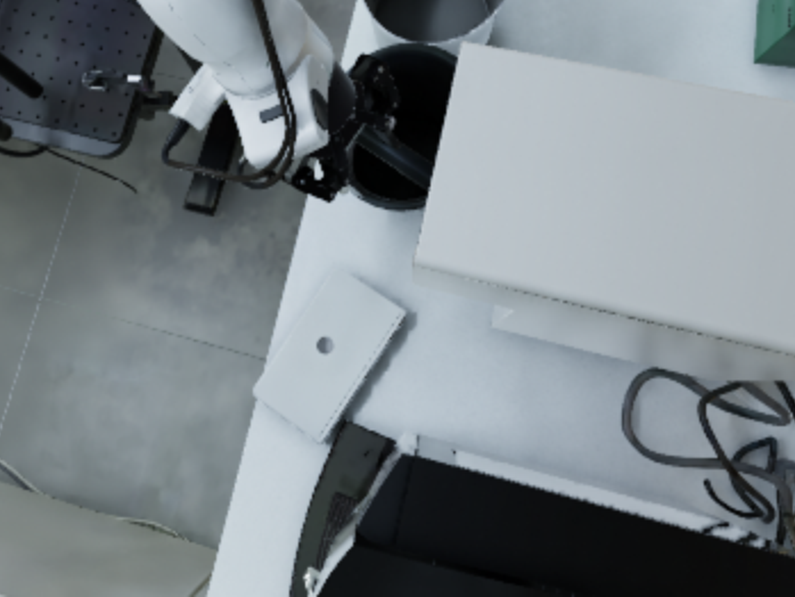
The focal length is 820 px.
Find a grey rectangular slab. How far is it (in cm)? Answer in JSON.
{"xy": [310, 404], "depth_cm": 92.7}
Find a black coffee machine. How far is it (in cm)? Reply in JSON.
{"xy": [552, 548], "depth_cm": 59.6}
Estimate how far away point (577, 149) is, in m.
0.590
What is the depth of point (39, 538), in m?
1.432
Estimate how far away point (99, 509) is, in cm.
180.2
